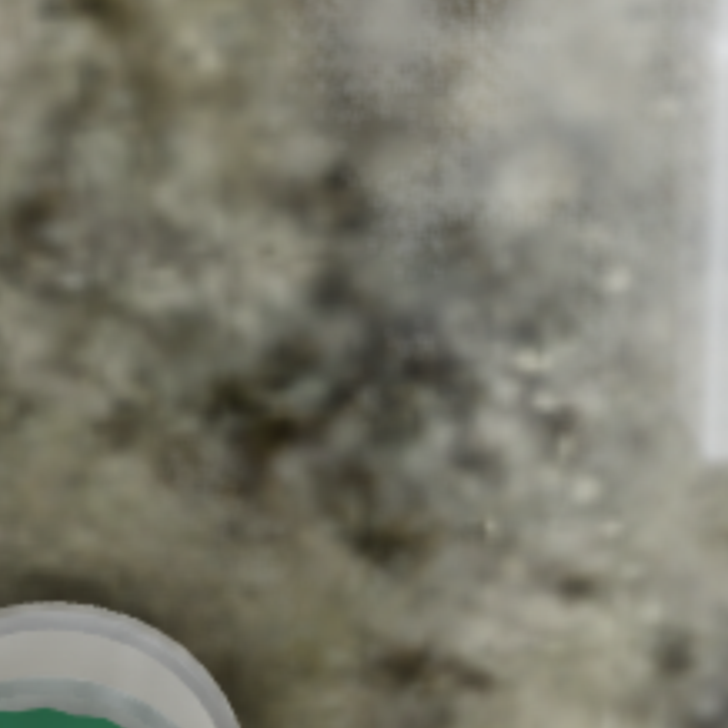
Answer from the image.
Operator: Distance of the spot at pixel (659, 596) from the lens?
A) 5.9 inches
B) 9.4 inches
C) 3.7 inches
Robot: A
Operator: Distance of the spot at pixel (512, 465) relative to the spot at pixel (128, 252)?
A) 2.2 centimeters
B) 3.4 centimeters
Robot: B
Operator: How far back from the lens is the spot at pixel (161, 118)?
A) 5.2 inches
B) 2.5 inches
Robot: A
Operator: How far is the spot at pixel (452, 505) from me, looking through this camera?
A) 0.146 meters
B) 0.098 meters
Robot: A
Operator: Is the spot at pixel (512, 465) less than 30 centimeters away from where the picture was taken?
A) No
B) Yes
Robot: B
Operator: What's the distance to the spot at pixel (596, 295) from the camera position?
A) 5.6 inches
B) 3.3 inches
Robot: A
